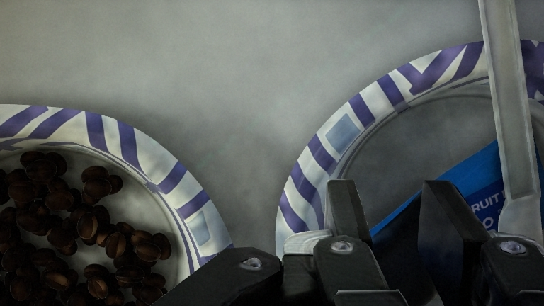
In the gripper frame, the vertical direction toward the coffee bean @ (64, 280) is down.
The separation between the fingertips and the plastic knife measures 0.071 meters.
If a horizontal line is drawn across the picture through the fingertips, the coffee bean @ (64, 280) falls below it.
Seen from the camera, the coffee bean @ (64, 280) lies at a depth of 0.249 meters.
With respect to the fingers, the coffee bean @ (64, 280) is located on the left.
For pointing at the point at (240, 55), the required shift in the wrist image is up.
